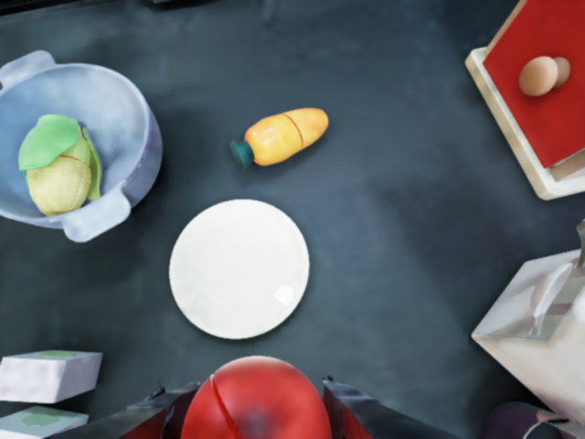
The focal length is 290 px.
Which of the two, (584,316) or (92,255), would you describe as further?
(92,255)

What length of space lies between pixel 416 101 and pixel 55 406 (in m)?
0.359

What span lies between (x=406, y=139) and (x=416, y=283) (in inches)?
4.79

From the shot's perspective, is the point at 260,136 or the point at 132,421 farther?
the point at 260,136

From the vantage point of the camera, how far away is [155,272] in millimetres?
218

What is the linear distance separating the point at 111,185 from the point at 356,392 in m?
0.232

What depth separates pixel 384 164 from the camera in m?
0.245

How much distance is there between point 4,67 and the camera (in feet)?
0.690

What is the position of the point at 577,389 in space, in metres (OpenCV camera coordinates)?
(0.141, 0.084, 0.145)

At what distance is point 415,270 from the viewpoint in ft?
0.714

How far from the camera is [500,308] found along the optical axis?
0.637 ft

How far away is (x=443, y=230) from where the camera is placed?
0.745ft

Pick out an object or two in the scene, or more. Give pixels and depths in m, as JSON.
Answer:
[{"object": "white block", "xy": [38, 386], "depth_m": 0.162}, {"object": "toy vegetable", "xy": [48, 131], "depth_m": 0.203}, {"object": "white plate", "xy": [240, 285], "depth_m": 0.211}]

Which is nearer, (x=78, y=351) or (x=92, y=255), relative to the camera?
(x=78, y=351)

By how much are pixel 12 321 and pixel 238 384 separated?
213mm

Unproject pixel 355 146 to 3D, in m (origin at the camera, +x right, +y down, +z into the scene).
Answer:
(0.054, -0.062, 0.250)

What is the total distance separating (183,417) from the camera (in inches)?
4.03

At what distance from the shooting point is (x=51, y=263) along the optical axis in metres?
0.220
